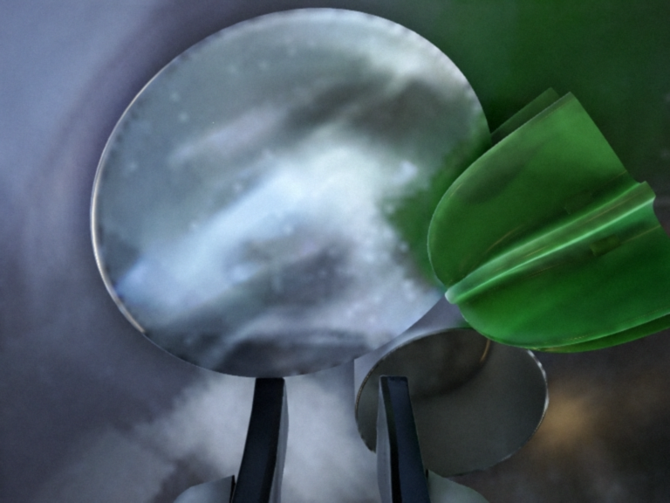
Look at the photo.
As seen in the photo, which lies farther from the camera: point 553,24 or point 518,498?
point 518,498
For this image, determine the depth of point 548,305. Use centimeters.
8.6
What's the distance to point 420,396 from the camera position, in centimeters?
15.0
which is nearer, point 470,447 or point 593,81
point 593,81
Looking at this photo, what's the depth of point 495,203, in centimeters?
8.8
